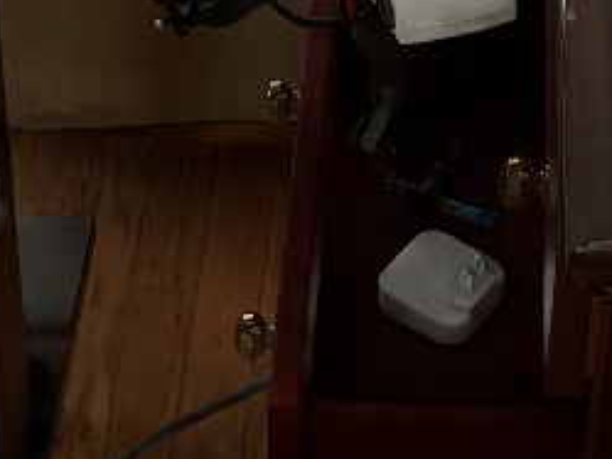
> Report the depth value at the point at <92, 357>.
A. 133 cm
B. 191 cm
C. 93 cm
B
> What depth would a depth sensor at the camera report for the point at <448, 30>?
A. 122 cm
B. 239 cm
C. 63 cm
A
> What is the depth value of the white power adapter @ <431, 293>?
A. 45 cm
B. 135 cm
C. 78 cm
D. 236 cm
B
> What is the Euclidean distance between the white power adapter @ <431, 293> and the point at <561, 281>?
A. 35 cm
B. 23 cm
B
> From this vantage point, how far off is the point at <333, 50>?
A. 141 cm
B. 294 cm
A
> If you measured straight from the point at <92, 357> to the point at <333, 50> with a ruler, what would you get?
A. 57 cm
B. 97 cm
C. 33 cm
D. 166 cm
A
> i need the depth for the point at <313, 217>
A. 73 cm
B. 129 cm
B
> Could you estimate how far the point at <384, 219> is from the camera?
A. 40 cm
B. 61 cm
C. 93 cm
D. 142 cm
D
